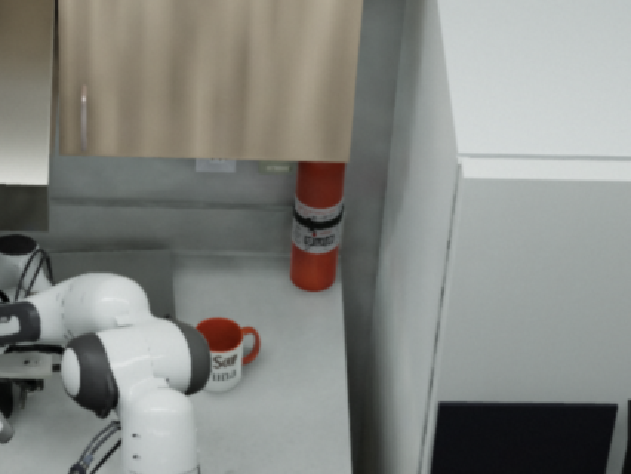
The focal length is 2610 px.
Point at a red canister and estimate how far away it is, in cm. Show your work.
Location: (317, 230)
Opposite edges: (293, 225), (340, 228)
Size in pixels = √((340 − 293)² + (228 − 225)²) = 47 px
Real size ≈ 8.1 cm
Distance from the camera = focal length × real size ÷ size in pixels = 2610 × 8.1 ÷ 47 = 449.8 cm
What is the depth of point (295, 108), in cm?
395.0
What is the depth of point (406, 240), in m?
4.132
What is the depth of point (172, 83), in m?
3.915
